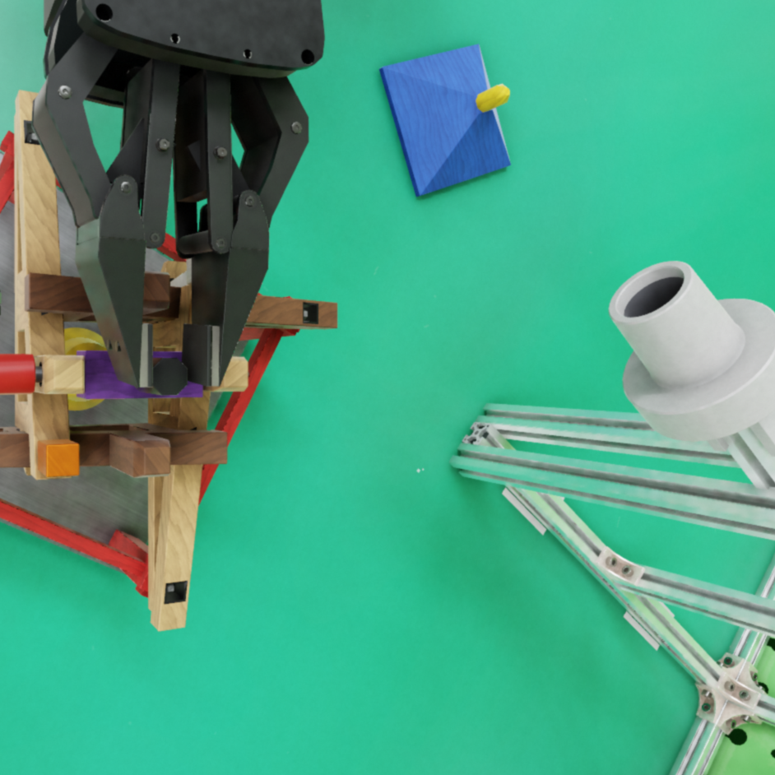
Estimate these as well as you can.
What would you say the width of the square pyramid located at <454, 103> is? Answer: 3.1in
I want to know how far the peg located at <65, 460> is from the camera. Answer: 10.6in
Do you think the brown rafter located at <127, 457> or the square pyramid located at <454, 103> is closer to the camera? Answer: the brown rafter
